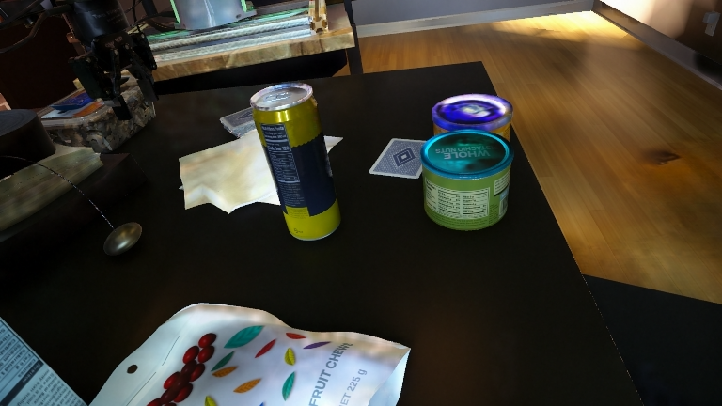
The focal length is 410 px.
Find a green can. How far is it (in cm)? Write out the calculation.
Pixel: (459, 206)
Endpoints: (424, 197), (507, 196)
Span in the image = √((507 − 424)² + (197 − 196)²) = 83 px
Actual span ≈ 7.8 cm
Depth = focal length × actual span ÷ span in the image = 410 × 7.8 ÷ 83 = 38.5 cm
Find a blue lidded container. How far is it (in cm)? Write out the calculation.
Pixel: (485, 108)
Endpoints: (432, 111), (513, 113)
Span in the image = √((513 − 432)² + (113 − 111)²) = 81 px
Actual span ≈ 8.6 cm
Depth = focal length × actual span ÷ span in the image = 410 × 8.6 ÷ 81 = 43.5 cm
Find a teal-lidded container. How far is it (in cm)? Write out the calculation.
Pixel: (453, 147)
Endpoints: (420, 154), (514, 154)
Span in the image = 514 − 420 = 94 px
Actual span ≈ 8.4 cm
Depth = focal length × actual span ÷ span in the image = 410 × 8.4 ÷ 94 = 36.6 cm
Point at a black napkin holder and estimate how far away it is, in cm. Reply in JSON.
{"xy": [108, 188], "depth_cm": 51.3}
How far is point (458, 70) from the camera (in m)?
0.730
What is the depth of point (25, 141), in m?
0.459
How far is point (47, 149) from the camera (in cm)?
49.0
